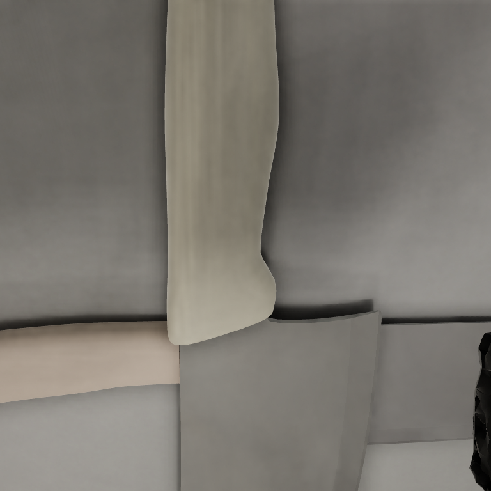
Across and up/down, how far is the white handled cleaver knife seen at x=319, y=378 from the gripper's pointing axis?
right 4 centimeters / down 6 centimeters
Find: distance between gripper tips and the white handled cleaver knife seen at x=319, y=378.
11 centimeters
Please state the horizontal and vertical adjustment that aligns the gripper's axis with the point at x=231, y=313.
right 1 centimeter / down 3 centimeters
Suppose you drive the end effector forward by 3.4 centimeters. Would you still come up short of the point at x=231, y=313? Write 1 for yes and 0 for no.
1
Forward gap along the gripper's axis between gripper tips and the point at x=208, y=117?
7 centimeters
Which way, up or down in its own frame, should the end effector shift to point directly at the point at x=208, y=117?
up
